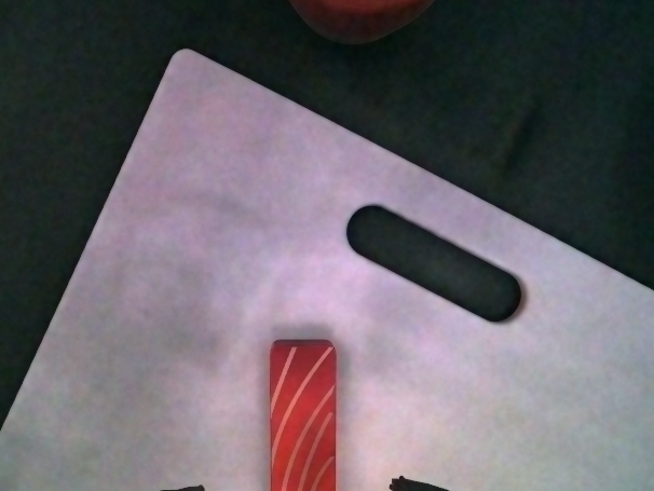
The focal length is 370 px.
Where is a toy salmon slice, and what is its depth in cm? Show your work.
Position in the image: (309, 406)
Opposite edges: (269, 432), (335, 432)
Size in pixels = 335 − 269 = 66 px
True size ≈ 2.6 cm
Depth = focal length × true size ÷ size in pixels = 370 × 2.6 ÷ 66 = 14.6 cm
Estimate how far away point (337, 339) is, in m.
0.16
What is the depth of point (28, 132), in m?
0.16
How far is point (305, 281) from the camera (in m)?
0.16
